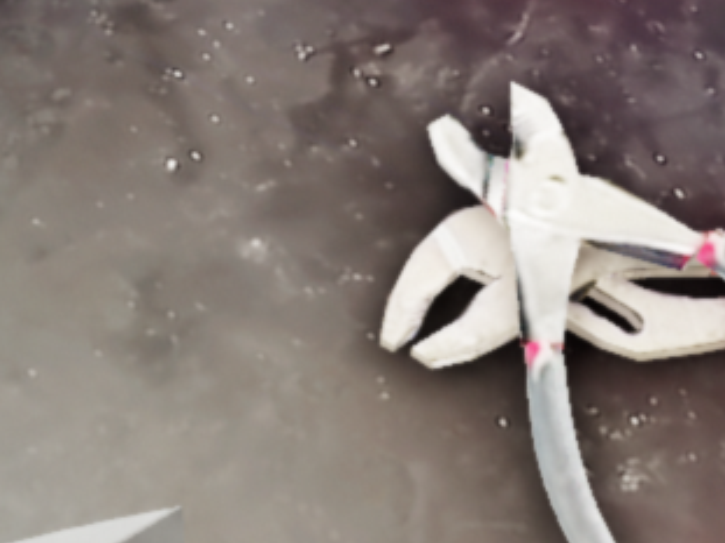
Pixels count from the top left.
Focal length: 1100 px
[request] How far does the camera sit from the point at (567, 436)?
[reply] Around 296 mm
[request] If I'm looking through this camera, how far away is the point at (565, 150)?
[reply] Around 335 mm
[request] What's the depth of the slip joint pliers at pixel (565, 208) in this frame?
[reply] Around 326 mm
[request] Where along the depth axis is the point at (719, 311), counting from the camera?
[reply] Around 322 mm
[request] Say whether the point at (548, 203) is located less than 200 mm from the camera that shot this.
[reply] No
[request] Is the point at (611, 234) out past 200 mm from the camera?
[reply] Yes
